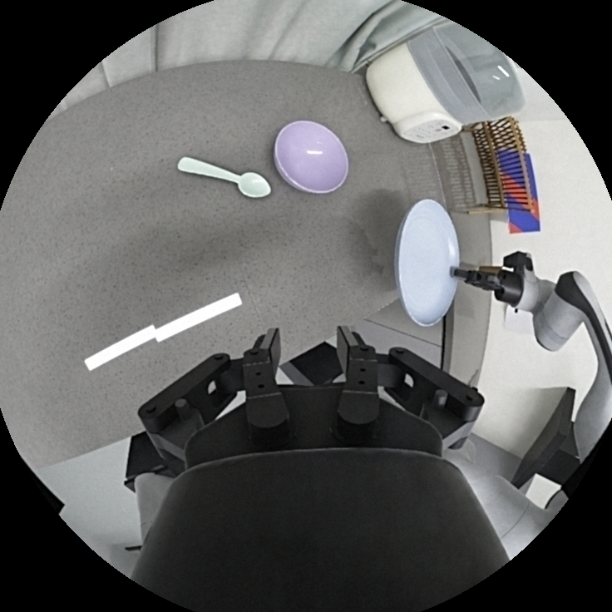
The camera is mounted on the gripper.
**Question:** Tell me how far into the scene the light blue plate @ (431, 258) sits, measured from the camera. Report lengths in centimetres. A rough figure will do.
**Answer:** Around 38 centimetres.

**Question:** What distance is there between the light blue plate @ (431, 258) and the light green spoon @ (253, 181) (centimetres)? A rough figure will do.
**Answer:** Around 35 centimetres.

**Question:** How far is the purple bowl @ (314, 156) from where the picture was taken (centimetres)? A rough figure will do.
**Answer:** Around 35 centimetres.

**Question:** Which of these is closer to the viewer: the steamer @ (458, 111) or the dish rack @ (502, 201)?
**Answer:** The steamer.

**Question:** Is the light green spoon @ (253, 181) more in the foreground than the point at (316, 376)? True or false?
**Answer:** True.

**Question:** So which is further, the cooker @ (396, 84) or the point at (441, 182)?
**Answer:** The point at (441, 182).

